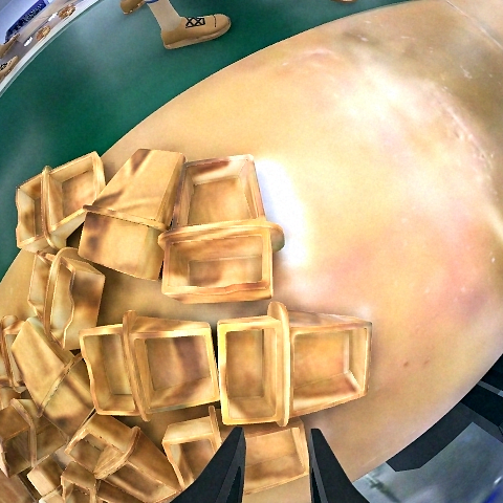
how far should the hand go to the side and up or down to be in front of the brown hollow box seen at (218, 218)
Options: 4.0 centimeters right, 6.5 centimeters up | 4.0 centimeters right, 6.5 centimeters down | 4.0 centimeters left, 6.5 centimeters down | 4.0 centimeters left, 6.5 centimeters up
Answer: 4.0 centimeters left, 6.5 centimeters up
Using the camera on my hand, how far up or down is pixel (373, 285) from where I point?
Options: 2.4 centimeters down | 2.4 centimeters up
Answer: 2.4 centimeters up
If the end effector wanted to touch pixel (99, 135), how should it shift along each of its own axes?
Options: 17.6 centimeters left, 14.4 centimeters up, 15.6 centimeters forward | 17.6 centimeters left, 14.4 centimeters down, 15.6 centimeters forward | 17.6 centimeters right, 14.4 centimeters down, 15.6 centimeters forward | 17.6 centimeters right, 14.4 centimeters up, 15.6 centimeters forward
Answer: 17.6 centimeters left, 14.4 centimeters up, 15.6 centimeters forward
